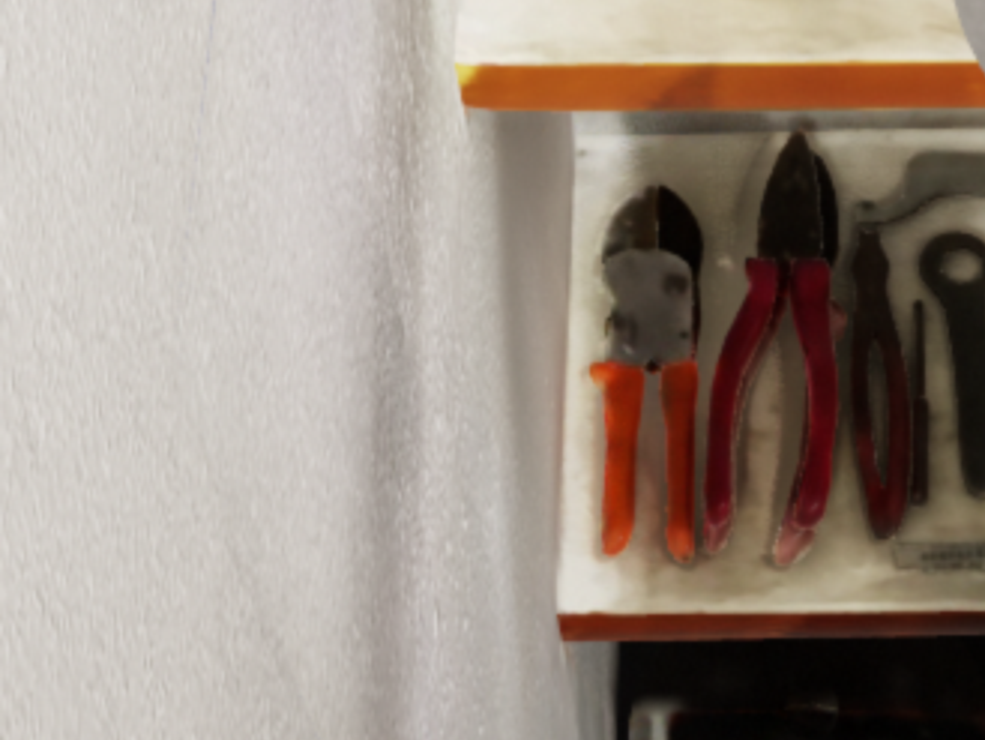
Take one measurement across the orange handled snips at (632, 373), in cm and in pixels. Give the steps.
Real size ≈ 5.2 cm
Opposite edges: (590, 372), (697, 375)
Size in the image = √((697 − 590)² + (375 − 372)²) = 107 px
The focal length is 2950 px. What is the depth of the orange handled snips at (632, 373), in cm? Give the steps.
Depth = focal length × real size ÷ size in the image = 2950 × 5.2 ÷ 107 = 143.4 cm
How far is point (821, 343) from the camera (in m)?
1.388
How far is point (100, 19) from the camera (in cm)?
54.6
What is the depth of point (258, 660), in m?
0.685
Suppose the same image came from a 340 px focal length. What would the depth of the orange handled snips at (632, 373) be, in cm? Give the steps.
Depth = focal length × real size ÷ size in the image = 340 × 5.2 ÷ 107 = 16.5 cm
